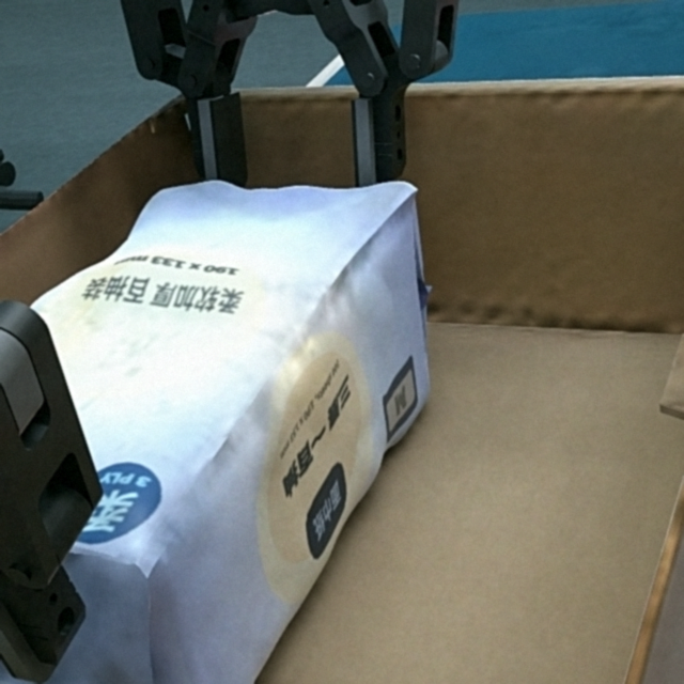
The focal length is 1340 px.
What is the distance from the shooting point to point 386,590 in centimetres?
42.8

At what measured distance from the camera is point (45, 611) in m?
0.301

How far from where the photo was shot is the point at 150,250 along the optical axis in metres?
0.439

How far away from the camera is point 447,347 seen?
55.6 centimetres

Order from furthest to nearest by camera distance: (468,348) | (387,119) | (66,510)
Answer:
(468,348), (387,119), (66,510)

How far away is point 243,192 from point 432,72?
0.267 ft

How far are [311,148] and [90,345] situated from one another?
193 millimetres

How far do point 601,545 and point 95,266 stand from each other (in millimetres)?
188

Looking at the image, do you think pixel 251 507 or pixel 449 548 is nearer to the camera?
pixel 251 507

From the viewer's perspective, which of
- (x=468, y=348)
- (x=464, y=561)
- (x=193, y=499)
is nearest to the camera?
(x=193, y=499)

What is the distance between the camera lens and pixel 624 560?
421 mm

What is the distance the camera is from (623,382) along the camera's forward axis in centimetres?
51.1

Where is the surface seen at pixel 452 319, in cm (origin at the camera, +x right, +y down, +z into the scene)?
(4.7, -1.0, 57.2)

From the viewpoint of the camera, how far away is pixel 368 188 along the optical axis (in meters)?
0.472

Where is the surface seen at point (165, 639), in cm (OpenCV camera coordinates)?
(-4.4, 7.5, 33.5)

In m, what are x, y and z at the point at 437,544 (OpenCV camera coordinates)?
(0.032, 0.067, 0.444)

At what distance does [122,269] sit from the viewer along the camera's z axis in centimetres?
42.1

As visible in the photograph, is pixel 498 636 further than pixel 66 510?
Yes

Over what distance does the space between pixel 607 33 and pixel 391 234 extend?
0.487 meters

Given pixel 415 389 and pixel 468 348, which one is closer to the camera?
pixel 415 389

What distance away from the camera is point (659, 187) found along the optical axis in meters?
0.512

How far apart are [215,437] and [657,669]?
0.139 metres

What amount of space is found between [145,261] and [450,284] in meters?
0.180
